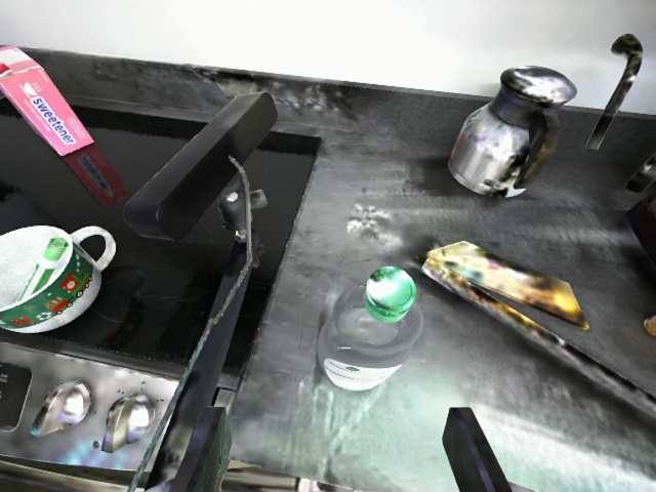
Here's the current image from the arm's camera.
The estimated depth of the long thin strip @ 477,294 from the camera is 41.5 centimeters.
From the viewpoint, the steel coffee carafe @ 517,130 is farther than point 555,451 by approximately 15.6 centimeters.
The long thin strip @ 477,294 and the packet @ 462,257 sit about 6.6 centimeters from each other.
The packet @ 462,257 has a depth from the camera of 45.8 centimeters.
As the crow flies, point 469,141 to the steel coffee carafe @ 517,130 is 7.2 centimeters.
